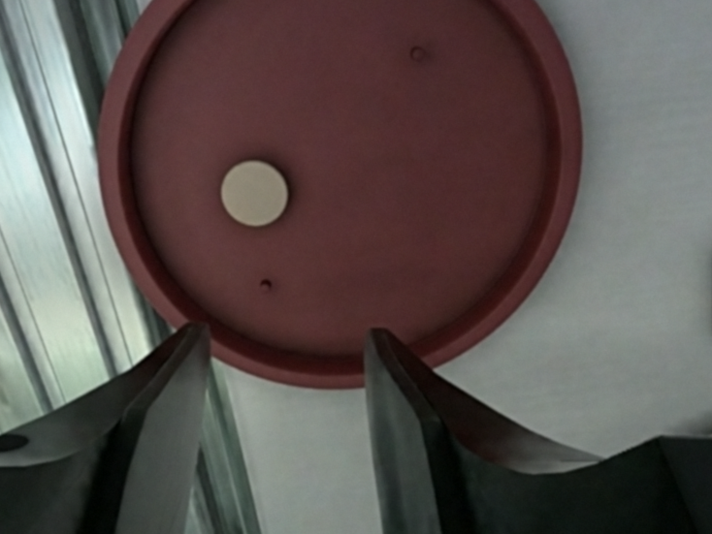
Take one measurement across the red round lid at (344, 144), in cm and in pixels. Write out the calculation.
True size ≈ 14.3 cm
Edge pixels: (104, 212), (575, 81)
Size in the image = sqrt((575 - 104)^2 + (212 - 81)^2) = 489 px
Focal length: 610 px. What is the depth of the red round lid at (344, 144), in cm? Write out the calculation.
Depth = focal length * true size / size in the image = 610 * 14.3 / 489 = 17.8 cm
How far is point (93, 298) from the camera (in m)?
0.224
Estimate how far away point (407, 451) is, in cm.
10.5
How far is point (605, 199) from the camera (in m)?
0.204
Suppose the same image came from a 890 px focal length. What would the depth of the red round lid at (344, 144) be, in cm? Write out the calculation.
Depth = focal length * true size / size in the image = 890 * 14.3 / 489 = 26.0 cm
